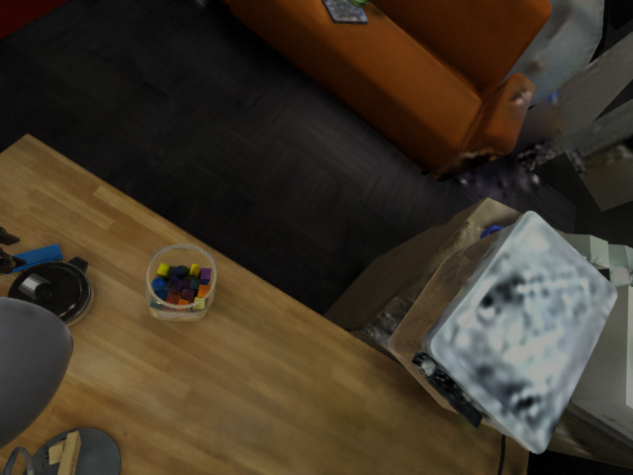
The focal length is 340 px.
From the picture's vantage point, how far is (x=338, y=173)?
6.642ft

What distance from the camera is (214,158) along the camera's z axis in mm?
1758

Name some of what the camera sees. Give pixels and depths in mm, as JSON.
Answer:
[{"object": "cord", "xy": [30, 472], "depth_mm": 346}, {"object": "flat rectangular slab", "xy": [346, 13], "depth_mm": 1889}, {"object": "grey pot", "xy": [79, 316], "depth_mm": 650}]

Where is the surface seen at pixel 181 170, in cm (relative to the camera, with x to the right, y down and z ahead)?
(-66.5, -32.9, 167.1)

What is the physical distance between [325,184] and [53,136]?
1.311 meters

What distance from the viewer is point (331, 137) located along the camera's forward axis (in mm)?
2101

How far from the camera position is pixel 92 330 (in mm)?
688

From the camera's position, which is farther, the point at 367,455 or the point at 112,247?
the point at 367,455

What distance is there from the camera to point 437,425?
893mm

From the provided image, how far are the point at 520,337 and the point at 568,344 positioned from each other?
0.112 meters

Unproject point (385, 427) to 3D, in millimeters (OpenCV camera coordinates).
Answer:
(170, 471, 840)

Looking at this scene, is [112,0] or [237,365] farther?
[112,0]

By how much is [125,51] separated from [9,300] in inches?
76.10

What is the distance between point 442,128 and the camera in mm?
1896

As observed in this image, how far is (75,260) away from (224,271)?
29.6 centimetres

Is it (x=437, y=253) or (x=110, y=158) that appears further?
(x=110, y=158)

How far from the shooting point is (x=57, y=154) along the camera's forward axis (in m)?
0.775

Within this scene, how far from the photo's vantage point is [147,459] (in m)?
0.651
